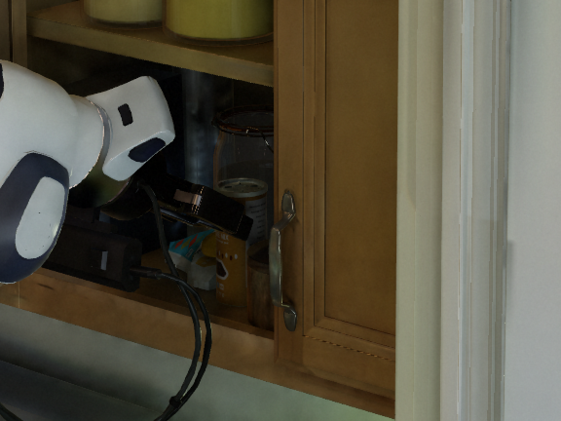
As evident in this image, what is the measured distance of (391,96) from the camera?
7.911 feet

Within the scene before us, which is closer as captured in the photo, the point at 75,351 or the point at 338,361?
the point at 338,361

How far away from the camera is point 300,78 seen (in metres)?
2.462

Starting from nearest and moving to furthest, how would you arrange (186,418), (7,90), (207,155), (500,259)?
(500,259)
(7,90)
(207,155)
(186,418)

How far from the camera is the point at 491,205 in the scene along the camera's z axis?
6.433 ft

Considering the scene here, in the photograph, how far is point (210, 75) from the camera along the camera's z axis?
2880 mm

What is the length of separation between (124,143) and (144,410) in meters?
0.662

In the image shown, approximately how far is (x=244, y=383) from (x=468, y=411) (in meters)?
1.064

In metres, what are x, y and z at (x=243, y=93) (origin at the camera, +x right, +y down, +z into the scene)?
(-0.038, -0.120, 2.958)

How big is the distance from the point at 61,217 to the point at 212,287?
1.127 feet

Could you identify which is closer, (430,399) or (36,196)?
(430,399)

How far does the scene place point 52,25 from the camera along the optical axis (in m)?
2.730

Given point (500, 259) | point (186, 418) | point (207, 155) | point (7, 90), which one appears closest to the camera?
point (500, 259)

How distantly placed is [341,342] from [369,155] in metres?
0.173

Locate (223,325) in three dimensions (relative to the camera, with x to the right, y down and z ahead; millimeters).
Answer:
(-52, 105, 2624)

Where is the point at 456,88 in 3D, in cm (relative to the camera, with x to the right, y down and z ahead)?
(11.8, -8.2, 195.2)

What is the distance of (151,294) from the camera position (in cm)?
272.2

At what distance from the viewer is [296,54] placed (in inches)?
96.79

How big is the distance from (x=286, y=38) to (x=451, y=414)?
0.539m

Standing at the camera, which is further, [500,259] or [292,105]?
[292,105]

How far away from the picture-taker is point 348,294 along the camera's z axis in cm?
249.4

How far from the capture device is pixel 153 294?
2.722m

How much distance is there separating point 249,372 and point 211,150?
0.356 m
